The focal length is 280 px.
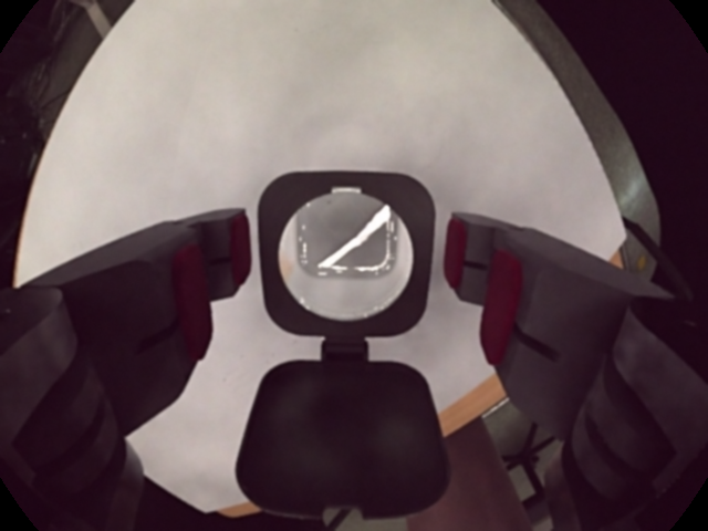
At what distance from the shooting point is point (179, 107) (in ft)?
0.534

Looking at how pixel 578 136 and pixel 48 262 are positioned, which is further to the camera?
pixel 48 262

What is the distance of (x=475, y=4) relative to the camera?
0.140m

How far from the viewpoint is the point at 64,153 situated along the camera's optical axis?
0.162 meters

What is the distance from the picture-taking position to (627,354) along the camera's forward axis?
24 mm

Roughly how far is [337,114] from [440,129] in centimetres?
7.1

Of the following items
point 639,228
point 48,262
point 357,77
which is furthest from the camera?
point 639,228

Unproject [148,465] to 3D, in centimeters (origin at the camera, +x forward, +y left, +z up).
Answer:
(30.1, 34.2, -33.2)

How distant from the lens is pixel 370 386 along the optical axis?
117 millimetres

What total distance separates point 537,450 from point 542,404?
1710 mm

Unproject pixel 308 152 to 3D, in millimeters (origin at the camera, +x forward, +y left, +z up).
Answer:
(178, 31, 76)

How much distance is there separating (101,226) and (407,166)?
0.271 meters

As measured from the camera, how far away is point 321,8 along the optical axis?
144 millimetres

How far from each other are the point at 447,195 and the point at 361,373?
0.434 ft

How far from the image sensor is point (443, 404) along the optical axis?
245mm

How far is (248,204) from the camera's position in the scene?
187 millimetres

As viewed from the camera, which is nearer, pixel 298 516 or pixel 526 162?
pixel 298 516

